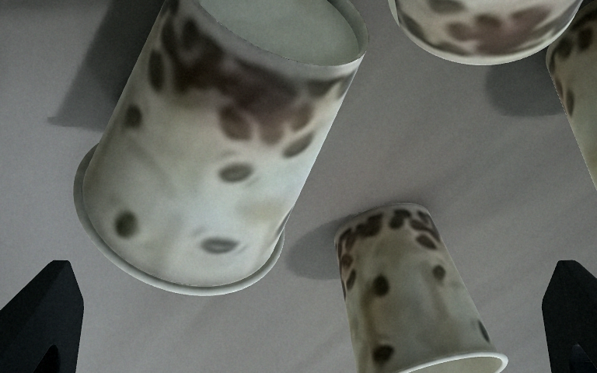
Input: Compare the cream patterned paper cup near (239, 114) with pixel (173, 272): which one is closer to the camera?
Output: The cream patterned paper cup near (239, 114), I think.
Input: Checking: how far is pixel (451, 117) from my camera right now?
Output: Pixel (451, 117) sits about 311 mm away.
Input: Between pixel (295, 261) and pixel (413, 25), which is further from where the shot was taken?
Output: Pixel (295, 261) is farther.
